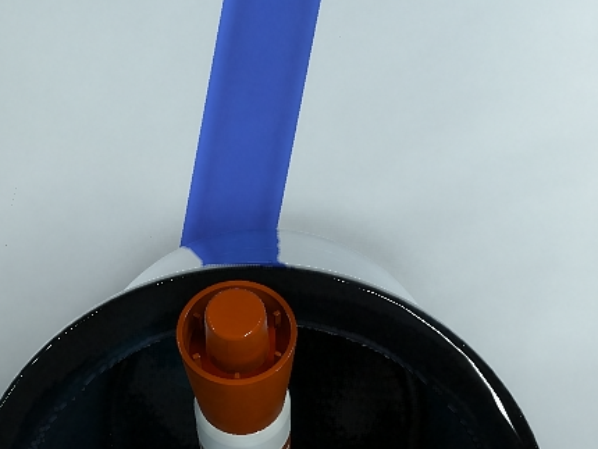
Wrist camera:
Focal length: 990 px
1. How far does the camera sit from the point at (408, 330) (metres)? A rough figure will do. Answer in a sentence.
The distance from the camera to the point at (408, 330) is 0.17 metres.
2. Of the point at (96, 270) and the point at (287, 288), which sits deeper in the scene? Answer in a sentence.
In terms of distance to the camera, between the point at (96, 270) and the point at (287, 288) the larger belongs to the point at (96, 270).
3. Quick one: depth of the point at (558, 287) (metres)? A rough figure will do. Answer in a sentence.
The point at (558, 287) sits 0.26 metres from the camera.
